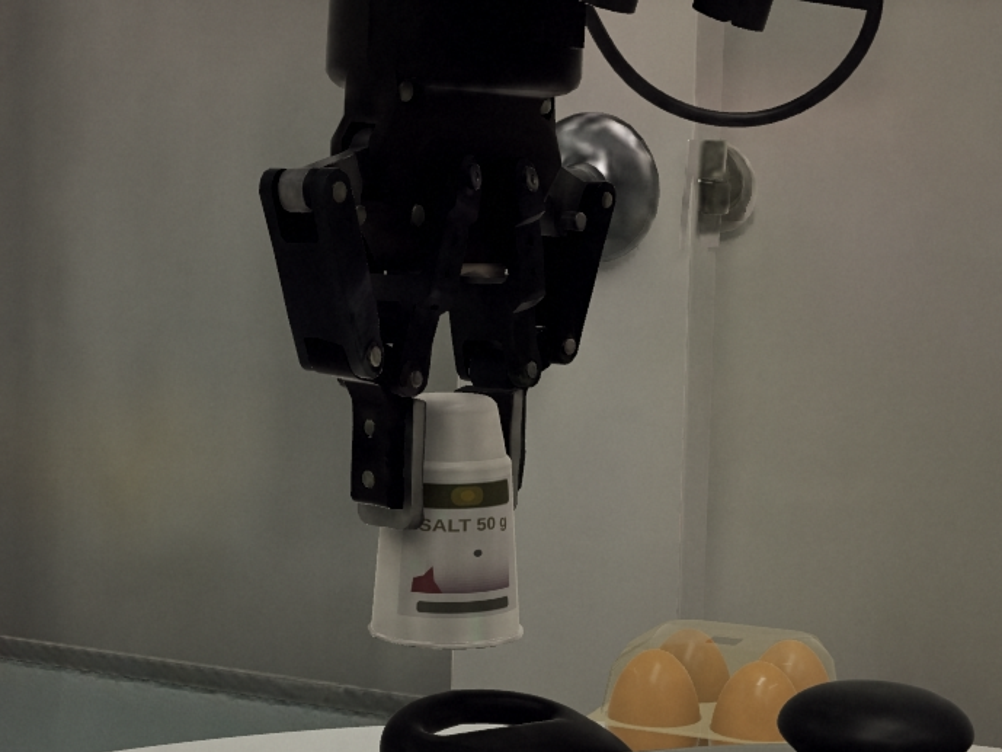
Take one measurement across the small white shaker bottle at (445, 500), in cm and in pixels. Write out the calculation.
Real size ≈ 7.3 cm
Edge pixels: (445, 392), (445, 650)
Size in pixels = 650 - 392 = 258 px
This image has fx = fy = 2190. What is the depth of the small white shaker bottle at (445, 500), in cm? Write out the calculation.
Distance = focal length * real size / size in pixels = 2190 * 7.3 / 258 = 62.0 cm
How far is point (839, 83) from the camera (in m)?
0.70
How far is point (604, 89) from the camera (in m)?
1.35
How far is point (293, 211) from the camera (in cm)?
58.7
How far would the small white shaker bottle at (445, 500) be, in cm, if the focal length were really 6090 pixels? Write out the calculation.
Distance = focal length * real size / size in pixels = 6090 * 7.3 / 258 = 172.3 cm
